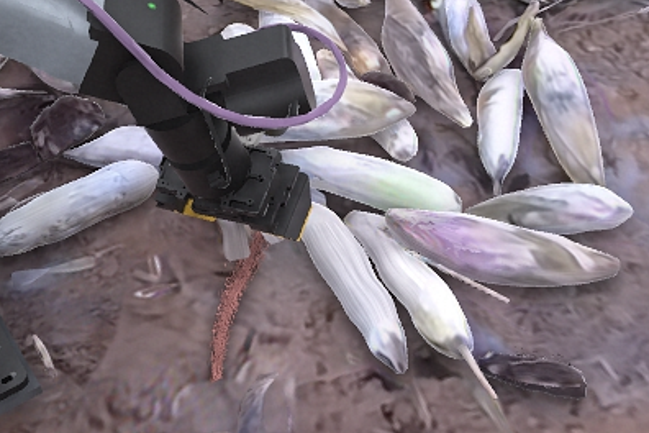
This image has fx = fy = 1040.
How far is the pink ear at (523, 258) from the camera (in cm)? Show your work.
Actual size ≈ 23.5 cm
Edge pixels: (390, 228), (607, 278)
Size in the image = √((607 - 390)² + (278 - 228)²) = 223 px
Depth = focal length · actual size / size in the image = 1040 · 23.5 / 223 = 109.6 cm
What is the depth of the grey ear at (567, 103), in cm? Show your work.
Actual size ≈ 5.9 cm
Edge pixels: (537, 116), (586, 95)
Size in the image = √((586 - 537)² + (116 - 95)²) = 53 px
Depth = focal length · actual size / size in the image = 1040 · 5.9 / 53 = 115.8 cm
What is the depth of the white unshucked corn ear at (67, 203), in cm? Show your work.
Actual size ≈ 5.0 cm
Edge pixels: (60, 187), (80, 231)
Size in the image = √((80 - 60)² + (231 - 187)²) = 48 px
Depth = focal length · actual size / size in the image = 1040 · 5.0 / 48 = 108.3 cm
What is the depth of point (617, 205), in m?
1.098
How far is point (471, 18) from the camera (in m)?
1.286
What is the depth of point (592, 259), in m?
1.061
